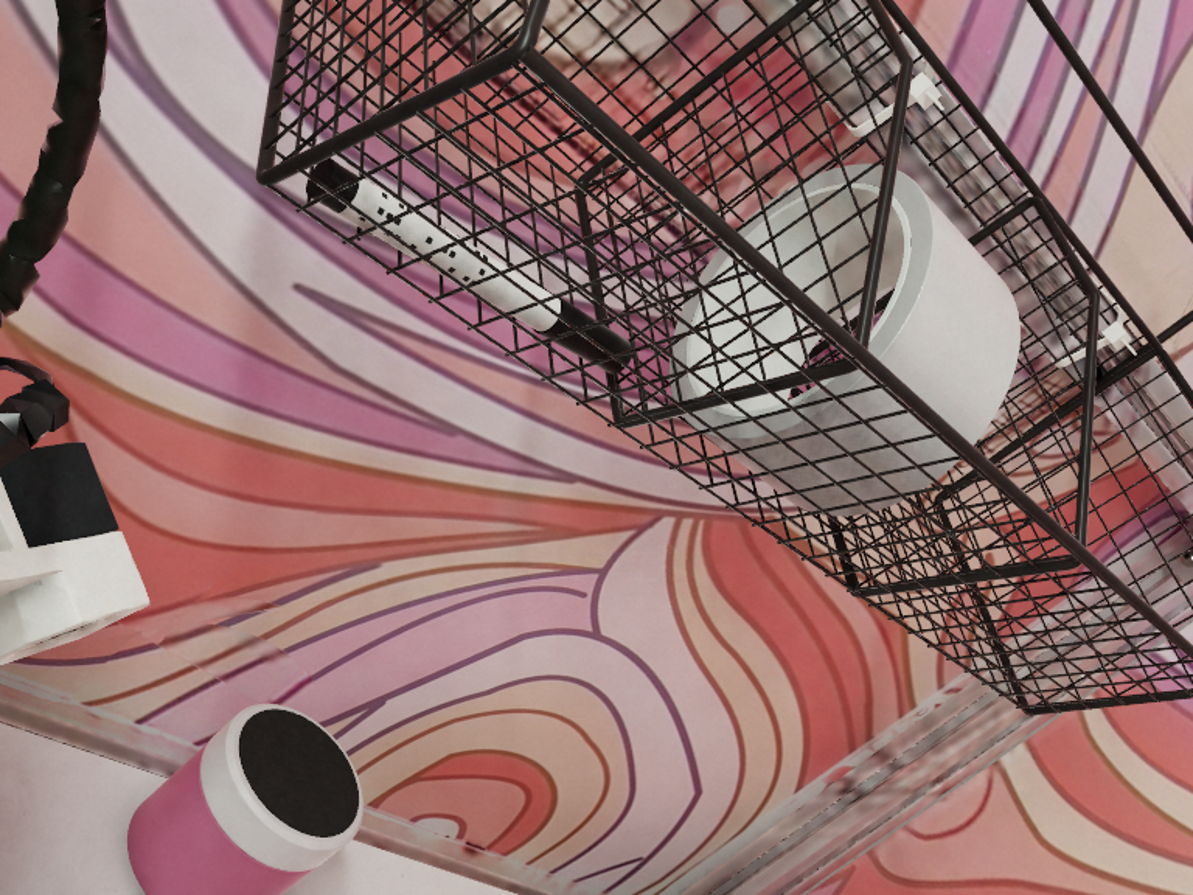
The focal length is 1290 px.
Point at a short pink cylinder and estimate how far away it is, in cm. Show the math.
Position in the image: (208, 811)
Edges: (188, 760), (299, 879)
Size in pixels = sqrt((299 - 188)^2 + (879 - 760)^2) = 163 px
Real size: about 5.7 cm
Depth = focal length * real size / size in pixels = 1290 * 5.7 / 163 = 45.1 cm
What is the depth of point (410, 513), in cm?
53.4
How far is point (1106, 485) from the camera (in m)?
0.647
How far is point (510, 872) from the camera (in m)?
0.721
